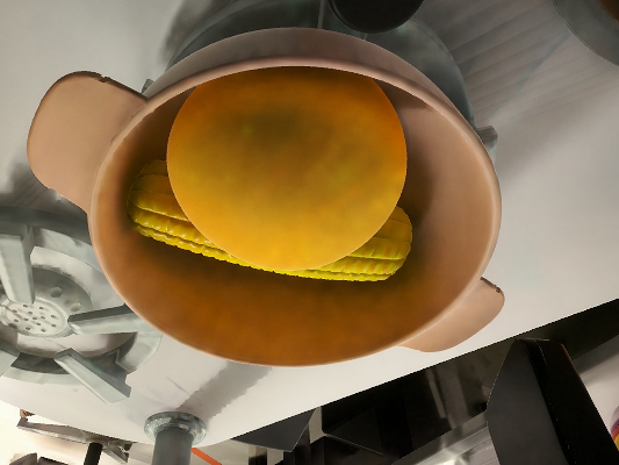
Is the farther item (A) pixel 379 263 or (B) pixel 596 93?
(B) pixel 596 93

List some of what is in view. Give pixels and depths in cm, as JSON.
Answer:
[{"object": "play kitchen", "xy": [44, 310], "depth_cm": 27.8}]

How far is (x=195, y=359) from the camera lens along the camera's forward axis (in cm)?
32.9

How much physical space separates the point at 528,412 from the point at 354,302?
134 mm

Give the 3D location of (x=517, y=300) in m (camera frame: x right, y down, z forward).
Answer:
(0.113, 0.037, 0.303)

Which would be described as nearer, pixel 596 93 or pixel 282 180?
pixel 282 180

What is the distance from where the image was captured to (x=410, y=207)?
0.21 meters

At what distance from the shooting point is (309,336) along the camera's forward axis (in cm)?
20.8

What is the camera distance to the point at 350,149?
135mm

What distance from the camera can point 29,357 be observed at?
1.045 ft

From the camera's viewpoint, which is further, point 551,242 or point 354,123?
point 551,242

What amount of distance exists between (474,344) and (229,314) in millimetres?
180

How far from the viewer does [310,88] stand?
0.13 m

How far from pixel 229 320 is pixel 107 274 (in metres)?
0.06

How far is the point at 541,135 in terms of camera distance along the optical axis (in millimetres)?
234

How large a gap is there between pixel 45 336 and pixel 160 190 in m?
0.17

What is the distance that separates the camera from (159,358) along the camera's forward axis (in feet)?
1.07

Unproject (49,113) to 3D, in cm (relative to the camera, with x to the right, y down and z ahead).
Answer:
(-6.3, -2.9, 13.1)
